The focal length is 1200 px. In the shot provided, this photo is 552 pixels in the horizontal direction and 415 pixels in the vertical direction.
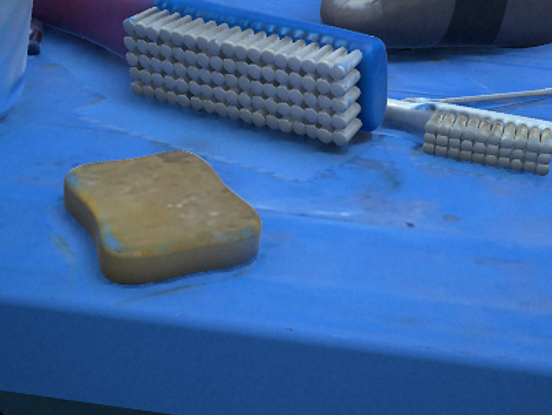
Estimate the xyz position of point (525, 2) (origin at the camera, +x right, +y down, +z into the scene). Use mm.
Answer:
(92, -76, 443)

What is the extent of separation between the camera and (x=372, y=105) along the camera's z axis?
14.23 inches

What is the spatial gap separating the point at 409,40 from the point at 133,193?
0.16m

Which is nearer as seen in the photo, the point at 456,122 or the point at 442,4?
the point at 456,122

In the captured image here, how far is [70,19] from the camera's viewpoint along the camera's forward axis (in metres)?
0.43

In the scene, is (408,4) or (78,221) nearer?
(78,221)

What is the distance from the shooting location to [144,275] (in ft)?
0.93

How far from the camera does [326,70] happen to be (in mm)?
347

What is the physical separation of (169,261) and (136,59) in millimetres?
118

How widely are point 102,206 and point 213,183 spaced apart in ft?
0.10

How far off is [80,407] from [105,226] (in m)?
0.42

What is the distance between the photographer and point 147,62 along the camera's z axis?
38.2 centimetres

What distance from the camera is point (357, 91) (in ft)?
1.17

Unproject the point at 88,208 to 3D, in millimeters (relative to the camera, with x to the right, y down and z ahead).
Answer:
(-47, 0, 301)

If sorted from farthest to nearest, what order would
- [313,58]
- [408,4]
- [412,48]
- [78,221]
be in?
[412,48]
[408,4]
[313,58]
[78,221]

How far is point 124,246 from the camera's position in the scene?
281 mm

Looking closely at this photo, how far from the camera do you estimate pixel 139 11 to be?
15.52 inches
